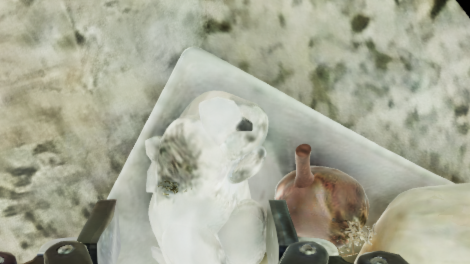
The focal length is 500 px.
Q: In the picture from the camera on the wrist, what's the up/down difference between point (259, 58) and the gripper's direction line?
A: Up 56 mm.
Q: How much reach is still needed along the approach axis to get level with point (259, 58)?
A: 42 mm.
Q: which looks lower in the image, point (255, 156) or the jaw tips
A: The jaw tips.
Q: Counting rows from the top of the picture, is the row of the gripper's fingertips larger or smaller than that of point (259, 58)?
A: Larger.
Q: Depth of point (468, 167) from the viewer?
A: 258 mm.
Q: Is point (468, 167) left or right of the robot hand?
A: Right.
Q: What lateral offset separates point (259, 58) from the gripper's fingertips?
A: Right 28 mm.
